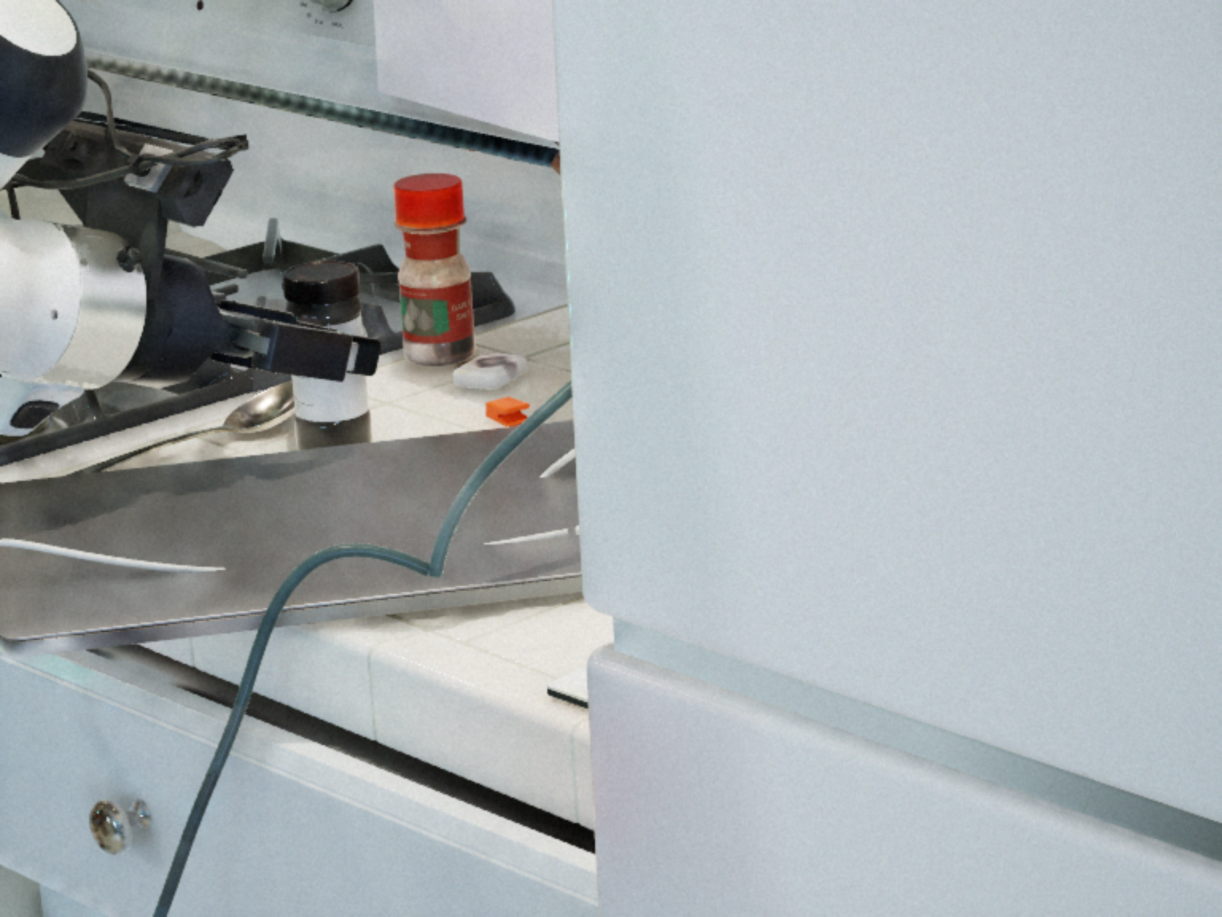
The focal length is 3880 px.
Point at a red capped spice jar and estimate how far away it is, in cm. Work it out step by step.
Location: (430, 268)
Edges: (431, 227), (440, 366)
Apparent span = √((440 − 431)² + (366 − 227)²) = 139 px
Physical span ≈ 8.9 cm
Distance = focal length × physical span ÷ apparent span = 3880 × 8.9 ÷ 139 = 248.4 cm
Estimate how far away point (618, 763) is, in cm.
149.0
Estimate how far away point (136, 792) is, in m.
2.111
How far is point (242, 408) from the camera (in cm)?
232.7
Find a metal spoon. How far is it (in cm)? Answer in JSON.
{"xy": [269, 413], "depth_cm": 232.8}
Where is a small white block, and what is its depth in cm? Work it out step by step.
Location: (498, 374)
Edges: (456, 368), (523, 373)
Apparent span = √((523 − 456)² + (373 − 368)²) = 67 px
Physical span ≈ 4.2 cm
Distance = focal length × physical span ÷ apparent span = 3880 × 4.2 ÷ 67 = 243.2 cm
